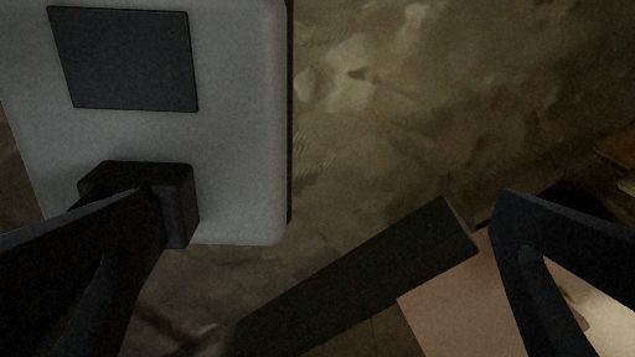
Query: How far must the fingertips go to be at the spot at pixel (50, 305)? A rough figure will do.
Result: 38 cm.
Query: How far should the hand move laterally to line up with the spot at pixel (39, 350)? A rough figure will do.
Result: Left: 25 cm.
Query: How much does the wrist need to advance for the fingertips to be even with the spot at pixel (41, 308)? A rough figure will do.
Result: 15 cm.
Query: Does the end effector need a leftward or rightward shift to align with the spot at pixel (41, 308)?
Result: Left.
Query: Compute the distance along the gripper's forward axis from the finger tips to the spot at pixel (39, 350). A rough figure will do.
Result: 12 cm.
